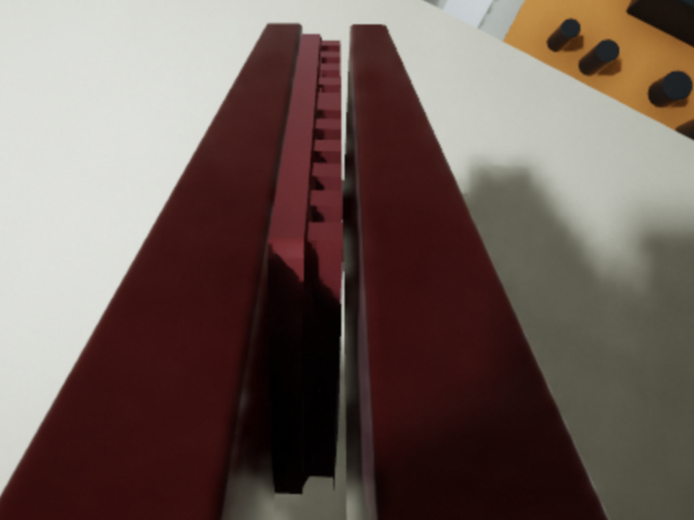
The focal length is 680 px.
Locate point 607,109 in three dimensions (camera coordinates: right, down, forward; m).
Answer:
(0.060, -0.035, 0.163)

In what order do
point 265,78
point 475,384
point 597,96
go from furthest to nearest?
1. point 597,96
2. point 265,78
3. point 475,384

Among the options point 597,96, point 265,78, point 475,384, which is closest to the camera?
point 475,384

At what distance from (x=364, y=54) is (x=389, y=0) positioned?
0.107 m

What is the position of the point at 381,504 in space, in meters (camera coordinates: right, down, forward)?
(0.001, 0.008, 0.023)

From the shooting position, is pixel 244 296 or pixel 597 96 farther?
pixel 597 96

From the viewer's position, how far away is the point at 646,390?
0.543ft

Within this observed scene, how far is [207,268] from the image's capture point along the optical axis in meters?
0.033

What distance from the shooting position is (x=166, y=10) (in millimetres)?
162

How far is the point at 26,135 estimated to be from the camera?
0.535 ft

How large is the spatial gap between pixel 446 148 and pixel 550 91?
2.7 centimetres

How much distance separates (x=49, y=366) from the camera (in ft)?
0.542

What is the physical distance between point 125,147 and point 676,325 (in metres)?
0.137

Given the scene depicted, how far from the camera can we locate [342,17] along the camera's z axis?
162 millimetres

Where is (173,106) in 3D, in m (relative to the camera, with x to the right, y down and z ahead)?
(-0.042, -0.037, 0.163)

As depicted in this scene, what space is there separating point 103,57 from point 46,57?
0.046ft

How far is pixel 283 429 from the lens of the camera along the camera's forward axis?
4.3 cm

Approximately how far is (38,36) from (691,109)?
0.175 m

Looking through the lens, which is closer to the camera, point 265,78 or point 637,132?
point 265,78

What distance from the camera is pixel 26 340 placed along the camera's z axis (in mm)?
165

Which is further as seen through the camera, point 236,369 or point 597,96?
point 597,96

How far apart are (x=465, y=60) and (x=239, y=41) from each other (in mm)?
54

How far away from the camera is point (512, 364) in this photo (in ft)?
0.094
